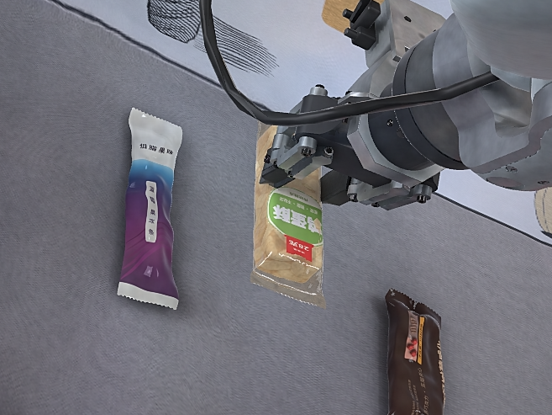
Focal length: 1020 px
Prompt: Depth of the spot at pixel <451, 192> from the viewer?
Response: 0.891 metres.

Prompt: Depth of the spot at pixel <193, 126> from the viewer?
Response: 0.765 metres.

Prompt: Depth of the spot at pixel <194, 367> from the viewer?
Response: 0.635 metres.

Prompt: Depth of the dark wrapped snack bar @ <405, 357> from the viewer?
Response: 0.715 metres.

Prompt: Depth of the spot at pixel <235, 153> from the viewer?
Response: 0.773 metres.

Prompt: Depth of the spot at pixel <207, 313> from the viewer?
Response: 0.666 metres.

